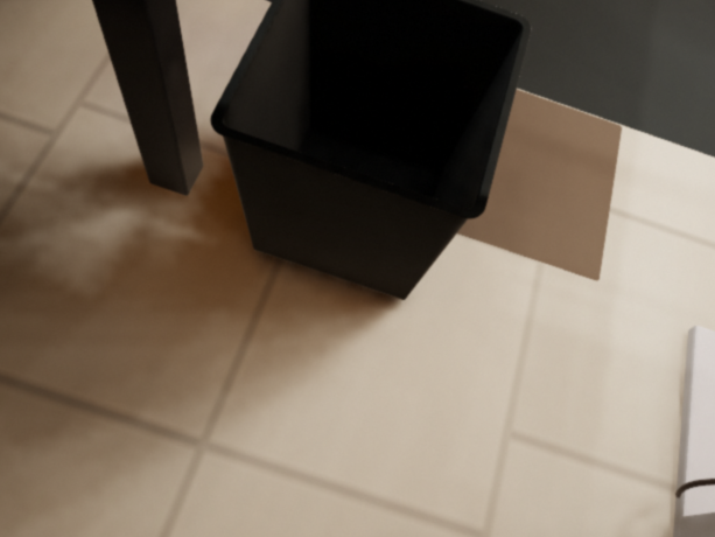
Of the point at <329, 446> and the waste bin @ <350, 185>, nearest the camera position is the waste bin @ <350, 185>.
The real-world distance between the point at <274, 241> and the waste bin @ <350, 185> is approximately 19.6 cm.
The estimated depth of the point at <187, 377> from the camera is 70.2 cm.
